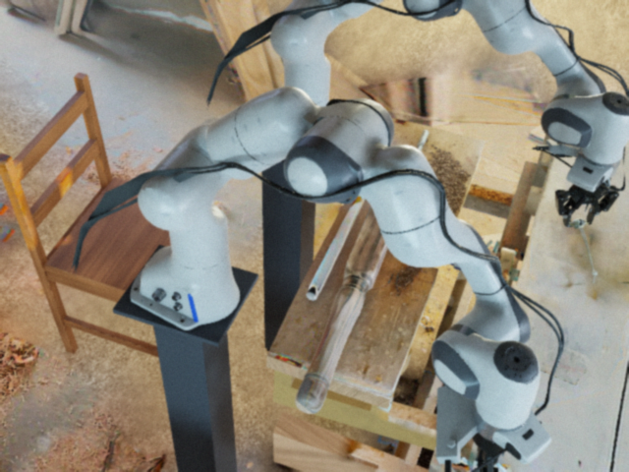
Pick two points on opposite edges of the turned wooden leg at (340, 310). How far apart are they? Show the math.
True span ≈ 5.9 cm
Opposite edges: (332, 307), (357, 317)
Span in pixels = √((357 − 332)² + (317 − 307)²) = 27 px
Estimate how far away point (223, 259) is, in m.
1.576
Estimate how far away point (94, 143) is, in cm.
242.4
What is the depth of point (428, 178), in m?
1.185
